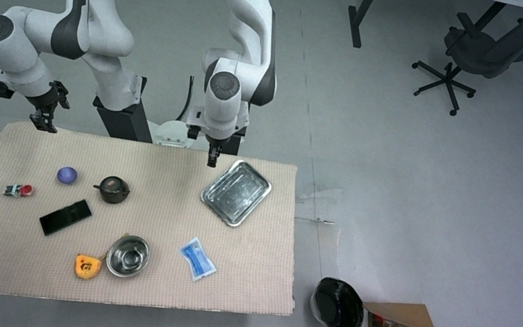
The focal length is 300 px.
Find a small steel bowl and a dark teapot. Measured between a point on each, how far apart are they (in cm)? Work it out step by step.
Small steel bowl: pixel (125, 251), depth ≈ 107.1 cm
Dark teapot: pixel (122, 194), depth ≈ 112.2 cm
Gap in the image plane ≈ 20.1 cm
Depth gap = 112.2 − 107.1 = 5.1 cm
Total distance = √(gap in the image plane² + depth gap²) = √(20.1² + 5.1²) = 20.7 cm
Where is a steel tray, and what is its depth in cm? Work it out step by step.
Location: (232, 193)
Edges: (219, 176), (254, 208)
Apparent span = √((254 − 219)² + (208 − 176)²) = 47 px
True span ≈ 19.5 cm
Distance from the camera = focal length × true span ÷ apparent span = 300 × 19.5 ÷ 47 = 124.5 cm
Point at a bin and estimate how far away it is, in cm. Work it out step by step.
Location: (326, 300)
Edges: (310, 301), (362, 301)
Apparent span = 362 − 310 = 52 px
True span ≈ 28.9 cm
Distance from the camera = focal length × true span ÷ apparent span = 300 × 28.9 ÷ 52 = 166.7 cm
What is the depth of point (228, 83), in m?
0.692
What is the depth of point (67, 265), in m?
1.021
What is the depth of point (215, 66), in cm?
75.4
